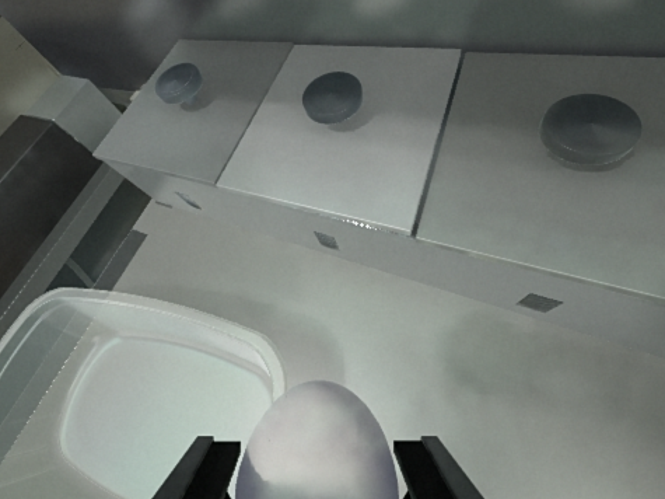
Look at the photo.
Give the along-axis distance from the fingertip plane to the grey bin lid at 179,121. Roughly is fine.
21 cm ahead.
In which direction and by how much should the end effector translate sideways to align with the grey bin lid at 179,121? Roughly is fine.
It comes to 13 cm to the left.
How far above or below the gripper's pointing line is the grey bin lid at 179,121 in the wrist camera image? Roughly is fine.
Should be 18 cm up.
